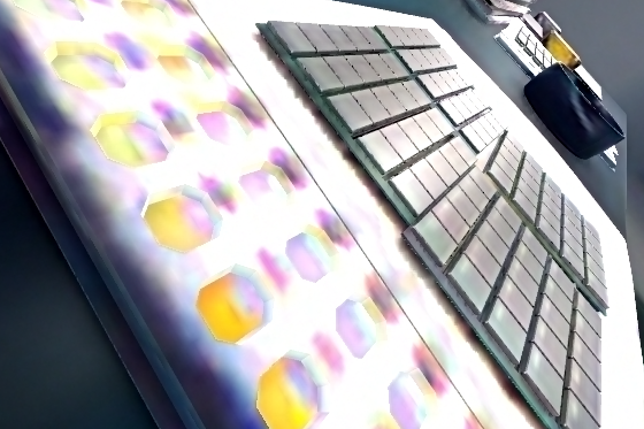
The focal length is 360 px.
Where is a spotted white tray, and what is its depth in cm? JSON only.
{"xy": [208, 246], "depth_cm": 10.5}
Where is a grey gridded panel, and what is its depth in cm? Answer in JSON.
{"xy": [504, 274], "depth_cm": 18.1}
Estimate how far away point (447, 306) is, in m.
0.152
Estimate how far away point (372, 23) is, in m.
0.282
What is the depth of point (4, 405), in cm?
7.0
